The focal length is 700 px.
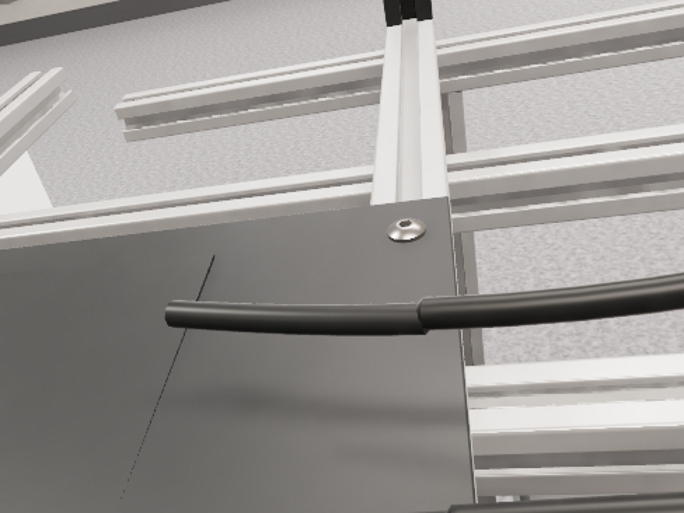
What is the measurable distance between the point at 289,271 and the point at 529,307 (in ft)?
0.264

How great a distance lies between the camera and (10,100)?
0.338m

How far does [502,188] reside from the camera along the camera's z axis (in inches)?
8.93

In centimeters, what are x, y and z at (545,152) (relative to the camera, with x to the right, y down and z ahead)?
(6.5, -3.3, 23.3)

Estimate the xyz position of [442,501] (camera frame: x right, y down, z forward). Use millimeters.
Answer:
(14, 35, 101)

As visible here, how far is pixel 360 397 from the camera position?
0.395ft

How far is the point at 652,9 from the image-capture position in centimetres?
32.7

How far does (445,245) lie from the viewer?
15.5cm

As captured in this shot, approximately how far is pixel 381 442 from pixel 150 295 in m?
0.071

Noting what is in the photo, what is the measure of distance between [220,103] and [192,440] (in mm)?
259

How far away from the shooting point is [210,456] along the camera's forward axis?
4.51 inches

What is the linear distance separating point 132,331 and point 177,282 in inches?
0.70

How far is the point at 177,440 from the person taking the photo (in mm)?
119

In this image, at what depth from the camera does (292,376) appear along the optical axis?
12.8 centimetres

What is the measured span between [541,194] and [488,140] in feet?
4.511

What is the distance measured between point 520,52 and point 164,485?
275mm

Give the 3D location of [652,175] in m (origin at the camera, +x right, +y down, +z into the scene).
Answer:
(0.093, -0.024, 0.221)

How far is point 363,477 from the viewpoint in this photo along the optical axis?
106 millimetres
